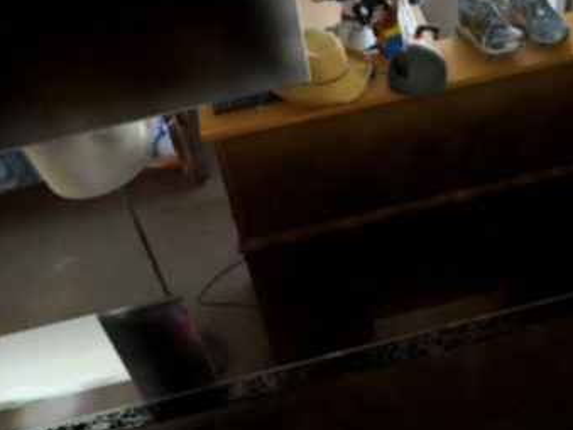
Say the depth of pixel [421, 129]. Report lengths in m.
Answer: It's 1.92 m away.
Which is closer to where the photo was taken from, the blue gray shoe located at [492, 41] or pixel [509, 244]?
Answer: The blue gray shoe located at [492, 41].
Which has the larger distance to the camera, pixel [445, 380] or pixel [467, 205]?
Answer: Pixel [445, 380] is further away.
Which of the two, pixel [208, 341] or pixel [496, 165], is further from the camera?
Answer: Pixel [208, 341] is the more distant one.
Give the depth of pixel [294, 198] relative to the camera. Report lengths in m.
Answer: That's 2.02 m.
